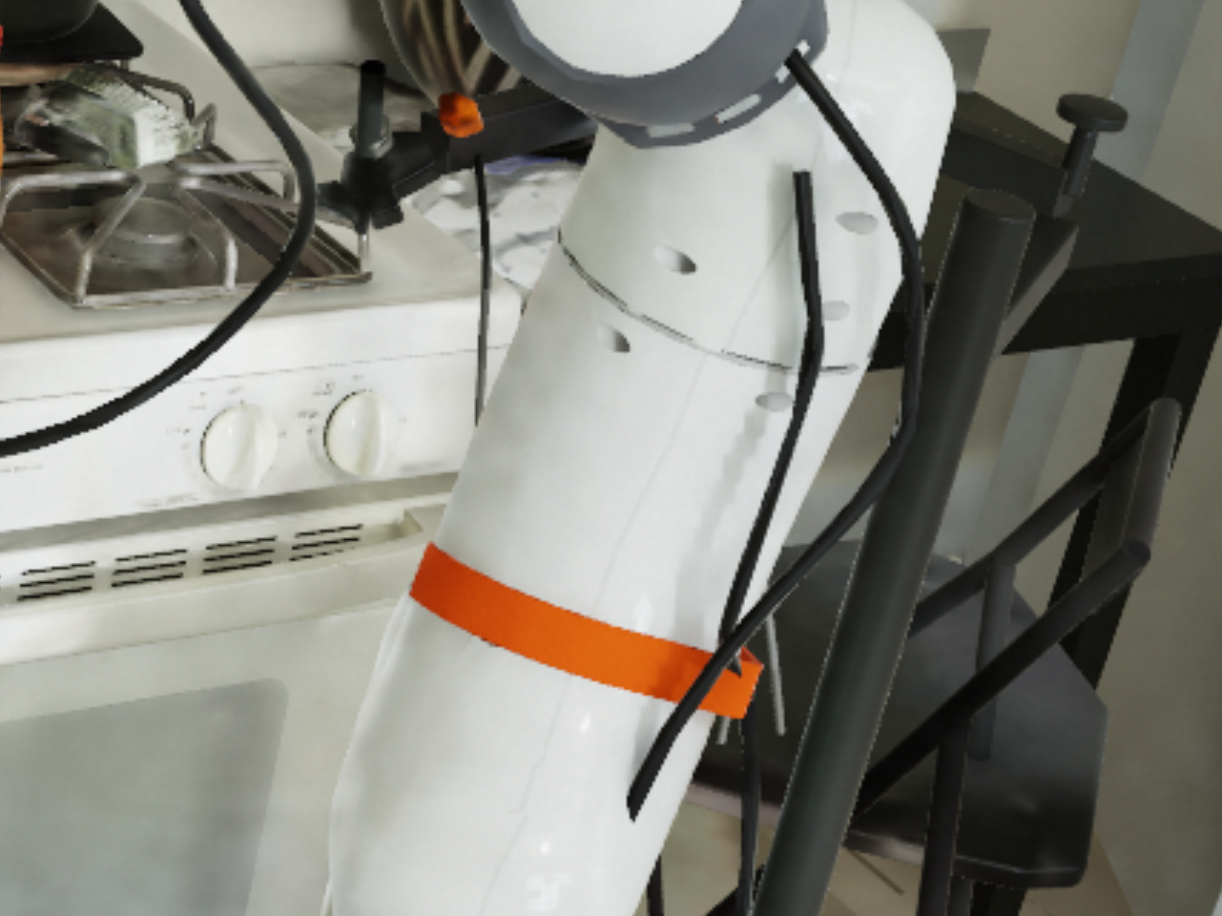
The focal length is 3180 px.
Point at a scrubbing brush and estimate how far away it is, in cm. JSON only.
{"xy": [95, 124], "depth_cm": 197.2}
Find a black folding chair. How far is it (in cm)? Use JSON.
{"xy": [988, 728], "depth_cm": 258.5}
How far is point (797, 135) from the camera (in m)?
0.965
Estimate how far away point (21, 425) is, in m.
1.822
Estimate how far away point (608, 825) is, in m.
1.032
